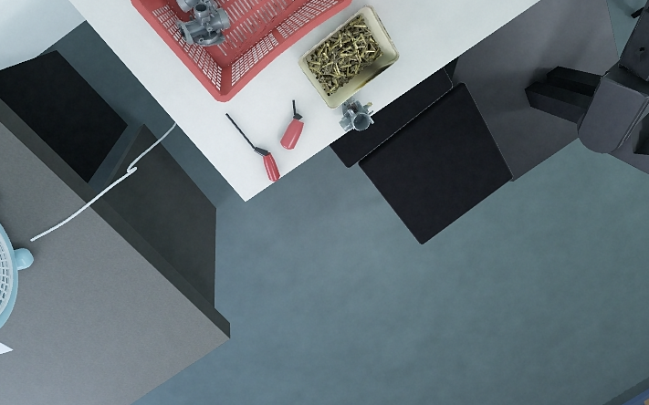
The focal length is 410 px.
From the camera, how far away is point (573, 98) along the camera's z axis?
1303 mm

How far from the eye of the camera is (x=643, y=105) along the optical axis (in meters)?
0.691

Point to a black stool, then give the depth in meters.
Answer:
(439, 152), 1.347 meters

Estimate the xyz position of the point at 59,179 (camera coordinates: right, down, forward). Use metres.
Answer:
(-0.518, -0.046, 0.797)

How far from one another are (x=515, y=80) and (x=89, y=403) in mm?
1673

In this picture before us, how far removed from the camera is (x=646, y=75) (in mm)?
682

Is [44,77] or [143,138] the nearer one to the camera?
[44,77]

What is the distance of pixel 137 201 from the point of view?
110.6 centimetres

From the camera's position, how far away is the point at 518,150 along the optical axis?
1611mm

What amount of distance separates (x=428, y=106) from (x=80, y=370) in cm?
120.2

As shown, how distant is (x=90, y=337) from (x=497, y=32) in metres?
1.508

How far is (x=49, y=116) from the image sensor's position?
1.058 meters

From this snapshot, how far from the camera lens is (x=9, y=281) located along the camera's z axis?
0.782 m

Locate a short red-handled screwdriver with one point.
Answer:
(293,126)

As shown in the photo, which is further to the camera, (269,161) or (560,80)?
(560,80)

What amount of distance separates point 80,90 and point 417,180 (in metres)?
1.137

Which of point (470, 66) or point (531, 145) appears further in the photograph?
point (531, 145)

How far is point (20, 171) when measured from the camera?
2.540ft

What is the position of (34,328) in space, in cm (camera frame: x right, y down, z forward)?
(-66.2, 28.8, 93.4)
